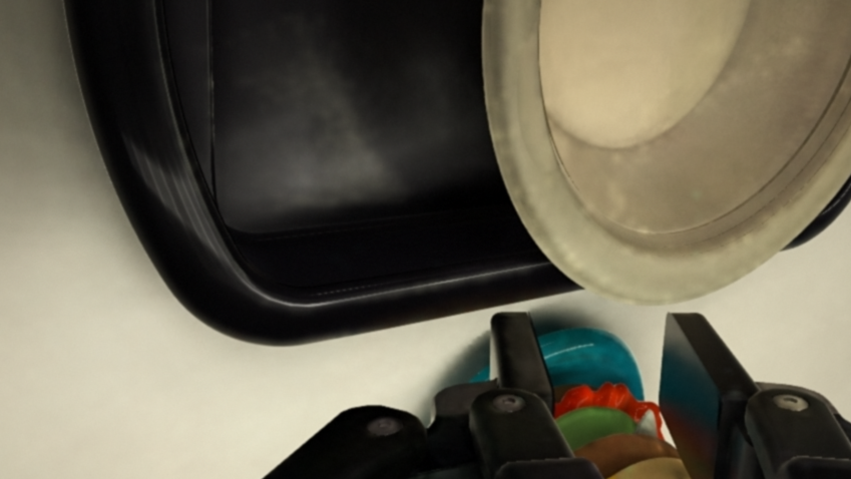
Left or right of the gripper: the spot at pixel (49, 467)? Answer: Left.
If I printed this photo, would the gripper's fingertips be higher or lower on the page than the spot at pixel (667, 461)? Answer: Higher.
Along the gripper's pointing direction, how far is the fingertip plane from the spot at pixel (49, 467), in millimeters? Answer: About 10 mm.
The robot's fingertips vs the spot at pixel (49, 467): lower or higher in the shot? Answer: Higher.
